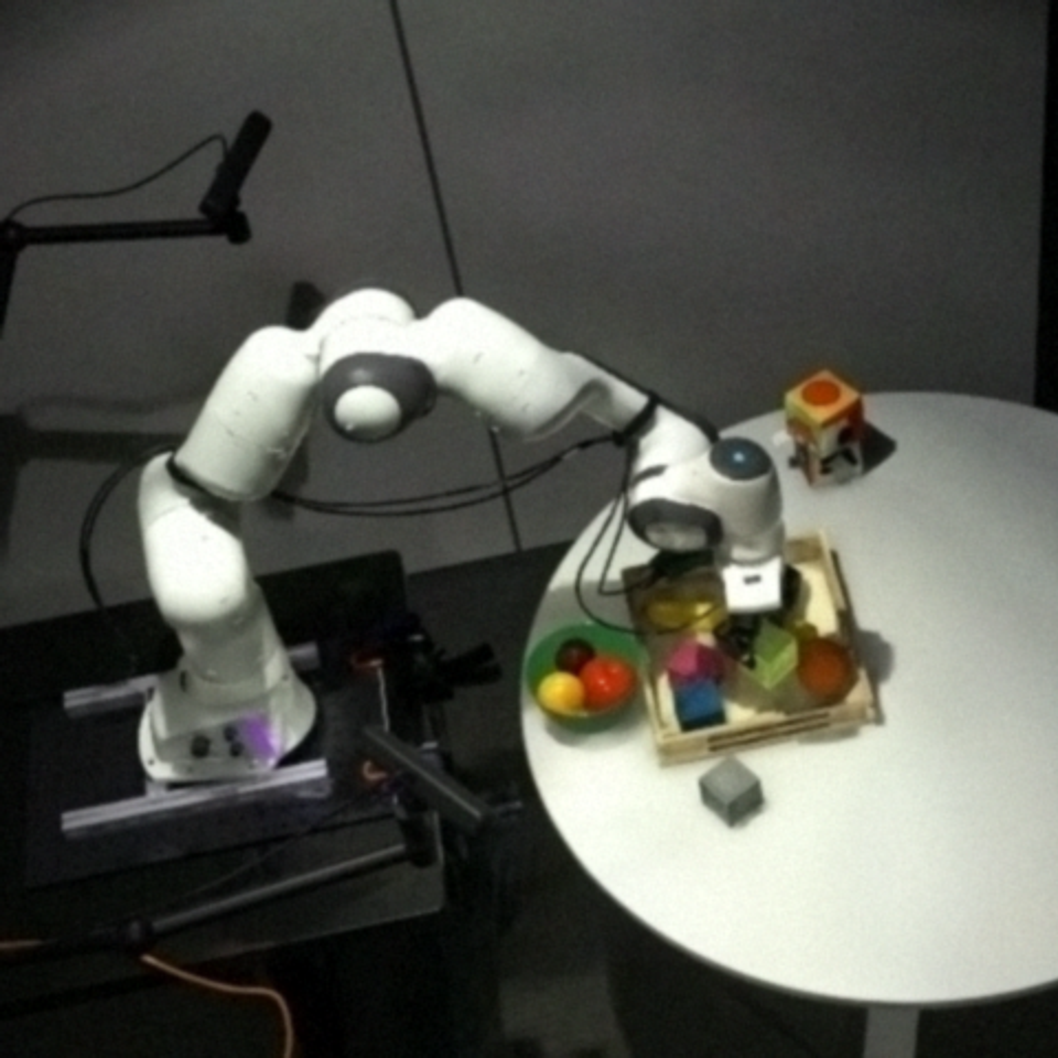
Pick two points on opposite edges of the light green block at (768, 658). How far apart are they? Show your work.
True size ≈ 6.9 cm
Endpoints: (756, 678), (786, 632)
Apparent size = √((786 − 756)² + (678 − 632)²) = 55 px
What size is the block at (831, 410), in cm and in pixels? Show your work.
True size ≈ 11.8 cm
Endpoints: (789, 436), (859, 394)
Apparent size = √((859 − 789)² + (436 − 394)²) = 82 px
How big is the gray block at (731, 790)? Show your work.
True size ≈ 7.4 cm
Endpoints: (709, 769), (751, 810)
Apparent size = √((751 − 709)² + (810 − 769)²) = 59 px
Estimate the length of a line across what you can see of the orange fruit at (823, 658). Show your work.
True size ≈ 7.2 cm
Endpoints: (823, 637), (823, 694)
Apparent size = 694 − 637 = 57 px
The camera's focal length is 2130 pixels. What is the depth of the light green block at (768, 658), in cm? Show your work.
Depth = focal length × true size / apparent size = 2130 × 6.9 / 55 = 267.2 cm
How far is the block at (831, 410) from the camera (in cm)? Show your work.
Depth = focal length × true size / apparent size = 2130 × 11.8 / 82 = 306.5 cm
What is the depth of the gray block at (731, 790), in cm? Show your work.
Depth = focal length × true size / apparent size = 2130 × 7.4 / 59 = 267.2 cm
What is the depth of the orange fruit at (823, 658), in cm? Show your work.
Depth = focal length × true size / apparent size = 2130 × 7.2 / 57 = 269.1 cm
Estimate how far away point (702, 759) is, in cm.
270.5
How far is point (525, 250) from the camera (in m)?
3.472
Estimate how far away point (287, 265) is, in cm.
339.8
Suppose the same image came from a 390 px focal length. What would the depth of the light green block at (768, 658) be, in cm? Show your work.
Depth = focal length × true size / apparent size = 390 × 6.9 / 55 = 48.9 cm
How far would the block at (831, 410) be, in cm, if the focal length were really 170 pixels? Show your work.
Depth = focal length × true size / apparent size = 170 × 11.8 / 82 = 24.5 cm
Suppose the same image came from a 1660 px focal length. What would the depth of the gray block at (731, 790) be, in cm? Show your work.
Depth = focal length × true size / apparent size = 1660 × 7.4 / 59 = 208.2 cm
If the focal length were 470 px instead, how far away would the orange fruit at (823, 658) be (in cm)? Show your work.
Depth = focal length × true size / apparent size = 470 × 7.2 / 57 = 59.4 cm
